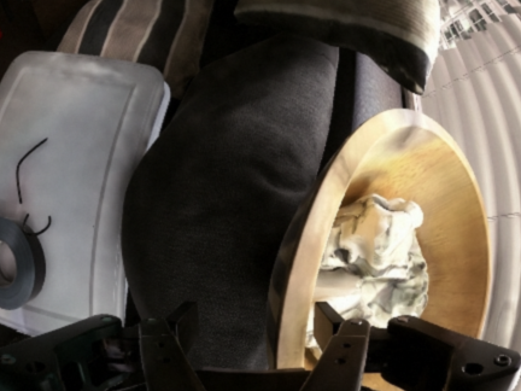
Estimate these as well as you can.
left or right of the jaws: the dark grey roll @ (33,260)
left

Camera distance of point (195,255)? Use millimeters.
239

Robot: what's my move to point (343,38) in my own frame, on all axes? Use millimeters. Positive means right and down and forward.
109, -284, 76

